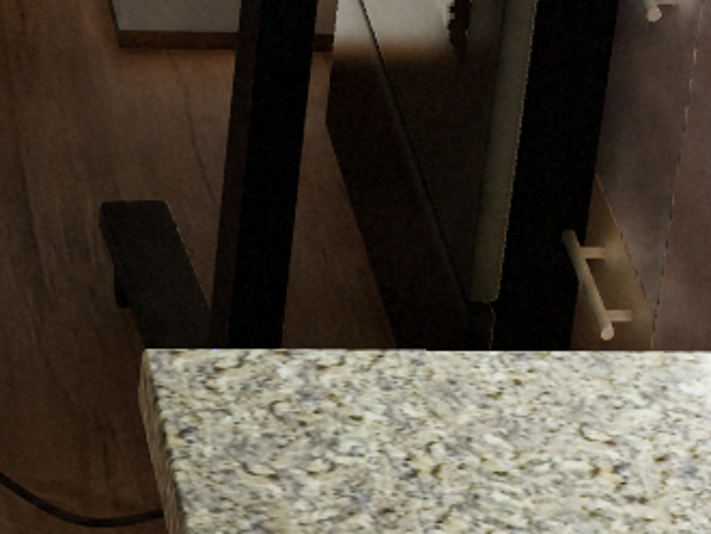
Prompt: From where this photo was taken, how far away is the drawer @ (634, 197)? A rough figure will do. Say it as you would aloud.
Response: four hundred fifteen centimetres

Prompt: For point (201, 125) and point (251, 44), whose distance to the camera is larger?
Response: point (201, 125)

Prompt: How far into the scene is point (488, 343), counting from the camera? A rough figure will do. Say it as you would aloud.
Response: four hundred thirty-nine centimetres

Prompt: Estimate depth: point (201, 151). A rough figure will do. Say it as you would aloud.
Response: five hundred twelve centimetres

Prompt: Tell which is farther away: point (59, 24) or point (696, 222).
Response: point (59, 24)

Prompt: camera to point (688, 171) distance pls
A rough figure will do. Say it as you would aloud.
Response: three hundred ninety-seven centimetres

